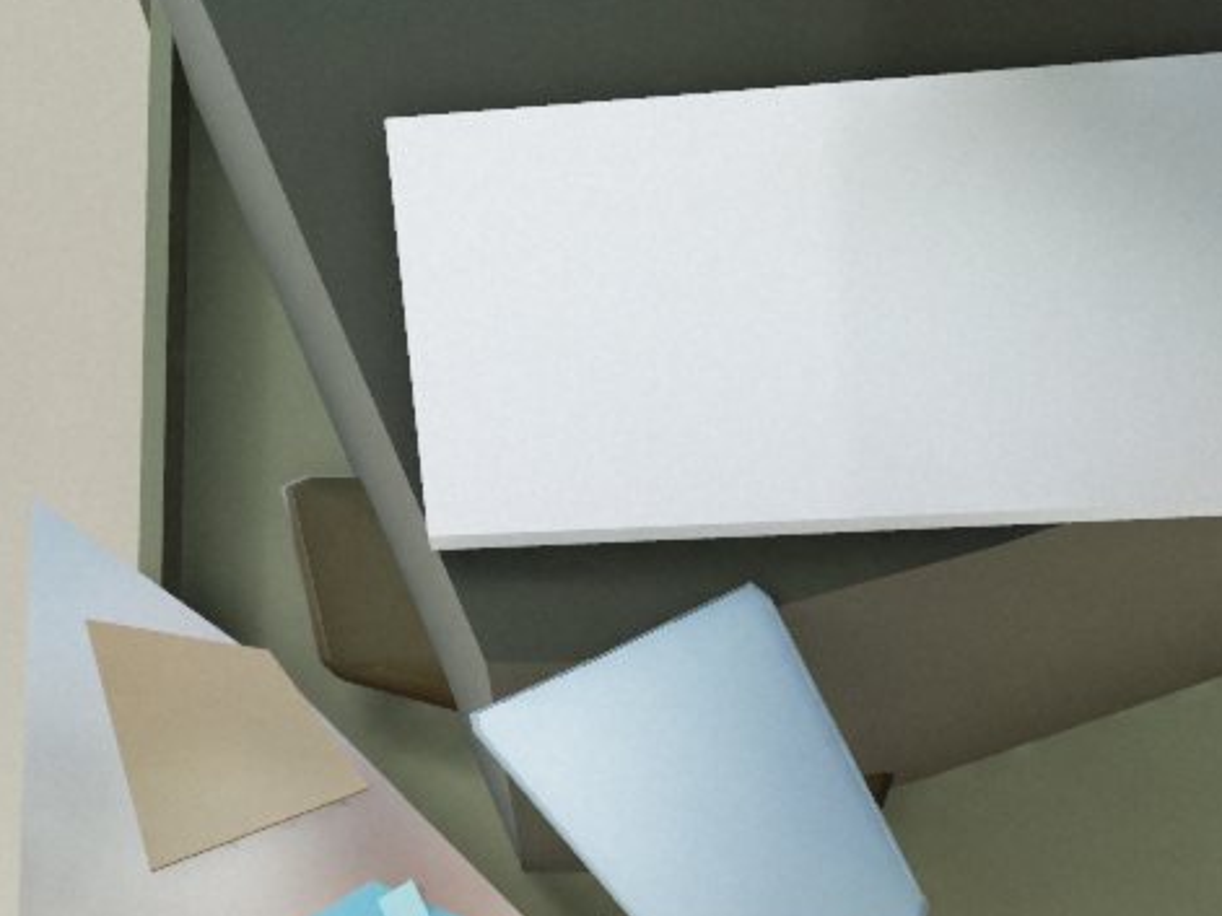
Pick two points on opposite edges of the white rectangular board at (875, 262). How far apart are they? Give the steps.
True size ≈ 8.2 cm
Edge pixels: (861, 80), (897, 529)
Apparent size = √((897 − 861)² + (529 − 80)²) = 450 px
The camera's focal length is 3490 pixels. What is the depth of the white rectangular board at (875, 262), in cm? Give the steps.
Distance = focal length × true size ÷ apparent size = 3490 × 8.2 ÷ 450 = 63.6 cm
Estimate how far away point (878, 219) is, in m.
0.609
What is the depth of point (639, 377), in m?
0.601
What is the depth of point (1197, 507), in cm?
60.3
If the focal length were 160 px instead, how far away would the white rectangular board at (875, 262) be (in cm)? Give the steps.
Distance = focal length × true size ÷ apparent size = 160 × 8.2 ÷ 450 = 2.9 cm
